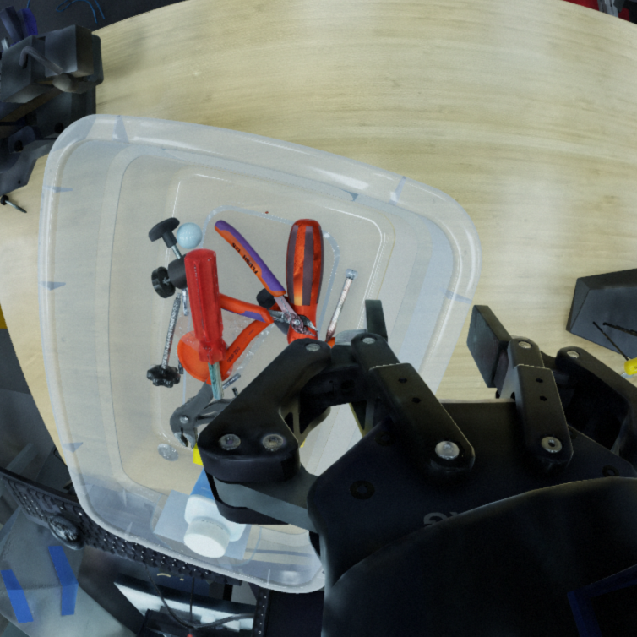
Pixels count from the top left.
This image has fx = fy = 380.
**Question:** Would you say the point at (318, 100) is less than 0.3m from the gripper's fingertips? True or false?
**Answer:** True.

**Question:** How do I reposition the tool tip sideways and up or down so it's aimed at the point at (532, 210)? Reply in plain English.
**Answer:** Needs 0.126m to the right and 0.032m up to point at the point at (532, 210).

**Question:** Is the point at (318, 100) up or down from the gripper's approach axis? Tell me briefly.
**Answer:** It's up.

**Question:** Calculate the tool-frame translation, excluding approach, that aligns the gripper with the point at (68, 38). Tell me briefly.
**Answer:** Move 0.238m to the left and 0.184m up.

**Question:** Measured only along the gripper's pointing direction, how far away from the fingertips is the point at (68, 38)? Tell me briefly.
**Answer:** 0.068m along the approach axis.

